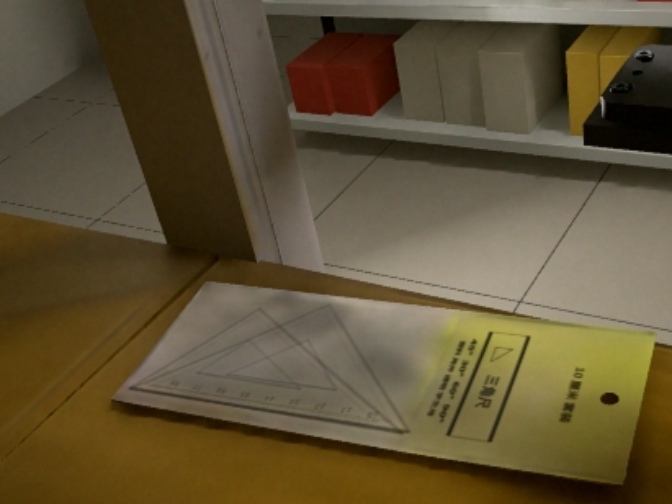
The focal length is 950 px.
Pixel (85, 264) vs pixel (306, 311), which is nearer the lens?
pixel (306, 311)
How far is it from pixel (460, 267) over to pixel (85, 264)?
164.0 centimeters
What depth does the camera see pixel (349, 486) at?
30.5 centimeters
